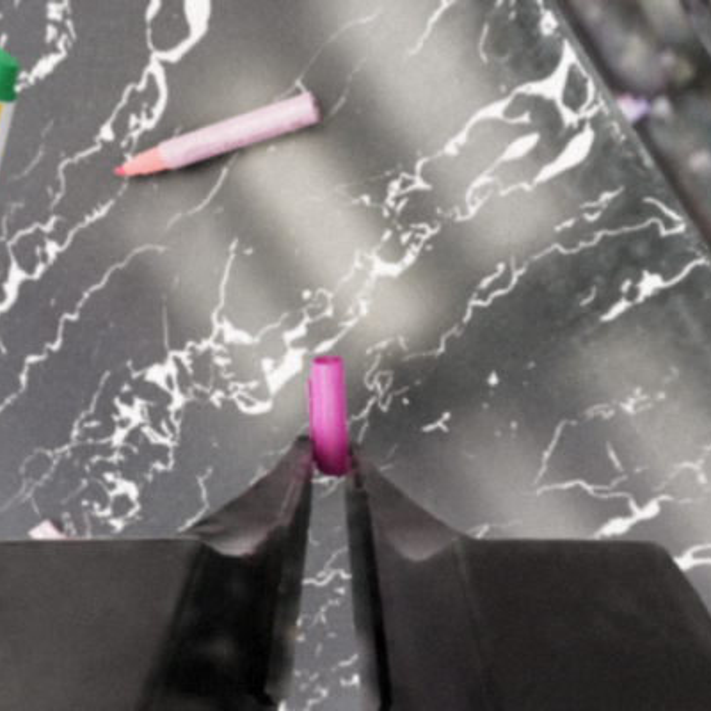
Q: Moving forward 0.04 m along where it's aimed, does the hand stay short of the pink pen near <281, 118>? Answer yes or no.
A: yes
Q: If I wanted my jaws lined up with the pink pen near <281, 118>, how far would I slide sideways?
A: left by 0.019 m
